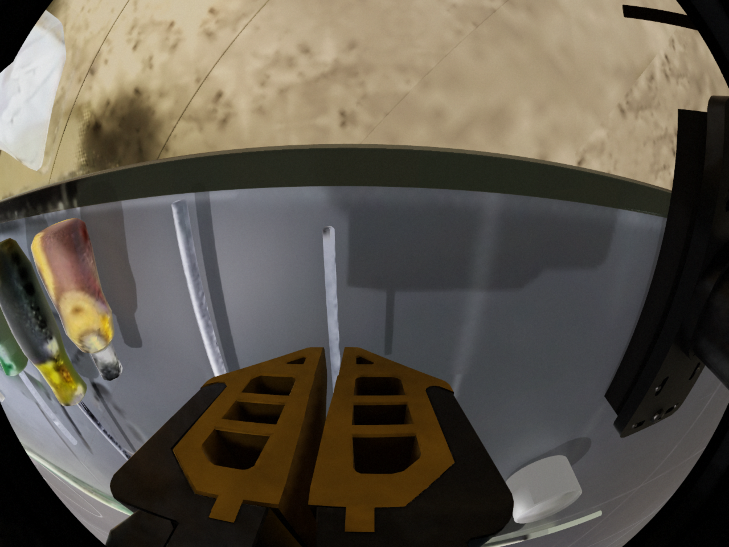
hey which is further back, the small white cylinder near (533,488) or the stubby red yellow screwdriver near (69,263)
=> small white cylinder
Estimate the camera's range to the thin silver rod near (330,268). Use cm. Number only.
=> 8.0
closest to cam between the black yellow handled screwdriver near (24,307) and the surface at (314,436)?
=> surface at (314,436)
